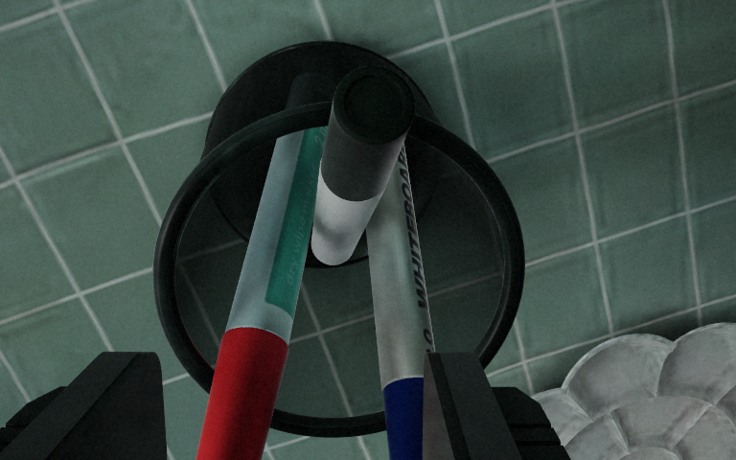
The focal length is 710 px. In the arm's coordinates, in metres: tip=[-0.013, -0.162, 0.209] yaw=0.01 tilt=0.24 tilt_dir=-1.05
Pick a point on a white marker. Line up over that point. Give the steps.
White marker: pixel (347, 221)
Where the gripper would land: (280, 145)
Error right in the image ≈ 0.016 m
Error up in the image ≈ -0.007 m
Image right, in the arm's axes = (cos(yaw), sin(yaw)) = (cos(0.01), sin(0.01)) = (1.000, 0.010)
Image up, in the arm's axes = (-sin(yaw), cos(yaw)) = (-0.010, 1.000)
Move = error right * image right + error up * image up = 0.016 * (1.000, 0.010) + (-0.007) * (-0.010, 1.000) = (0.016, -0.007) m
Target = tip + move = (-0.013, -0.162) + (0.016, -0.007) = (0.003, -0.169) m
Length of the move = sqrt(0.016^2 + (-0.007)^2) = 0.017 m
Lined up before moving (within 0.02 m)? 0.017 < 0.02, so yes
